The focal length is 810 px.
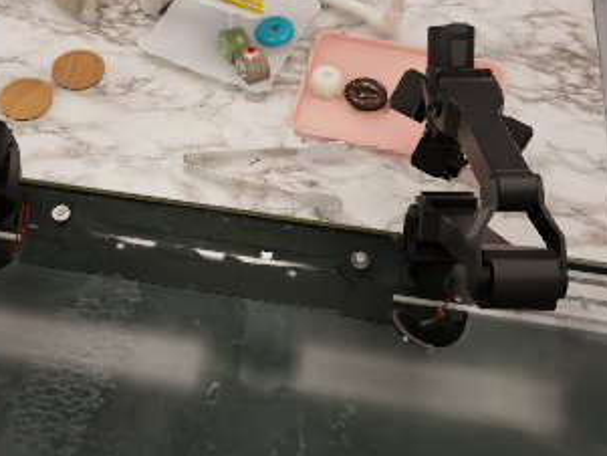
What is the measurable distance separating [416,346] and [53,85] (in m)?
0.690

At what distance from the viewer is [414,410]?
102.8 centimetres

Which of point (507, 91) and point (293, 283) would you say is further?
point (507, 91)

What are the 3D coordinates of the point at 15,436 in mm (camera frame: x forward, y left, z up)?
(957, 351, -256)

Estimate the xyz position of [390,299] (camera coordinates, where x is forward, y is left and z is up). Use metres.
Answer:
(1.104, -0.113, -0.095)

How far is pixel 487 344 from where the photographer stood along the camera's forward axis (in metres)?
1.086

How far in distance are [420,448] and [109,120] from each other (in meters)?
0.657

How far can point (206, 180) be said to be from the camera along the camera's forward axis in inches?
46.54

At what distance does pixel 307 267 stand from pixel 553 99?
50.5 centimetres

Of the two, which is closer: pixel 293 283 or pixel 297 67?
pixel 293 283

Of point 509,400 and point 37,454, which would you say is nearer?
point 37,454

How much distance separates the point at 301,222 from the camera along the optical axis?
117.9cm

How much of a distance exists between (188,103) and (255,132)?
0.119m

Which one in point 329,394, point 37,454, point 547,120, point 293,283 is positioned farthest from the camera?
point 547,120

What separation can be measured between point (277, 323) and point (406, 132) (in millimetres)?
382

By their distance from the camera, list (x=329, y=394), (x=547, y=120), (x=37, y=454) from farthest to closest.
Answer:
(x=547, y=120) → (x=329, y=394) → (x=37, y=454)

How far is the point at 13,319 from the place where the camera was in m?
1.037

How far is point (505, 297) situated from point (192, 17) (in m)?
0.810

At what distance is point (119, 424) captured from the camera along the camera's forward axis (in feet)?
3.211

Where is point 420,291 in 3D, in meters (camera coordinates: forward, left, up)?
(1.105, -0.153, -0.084)

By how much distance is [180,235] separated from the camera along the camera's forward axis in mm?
1127

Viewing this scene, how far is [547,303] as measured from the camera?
0.774 m

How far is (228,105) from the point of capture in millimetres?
1262
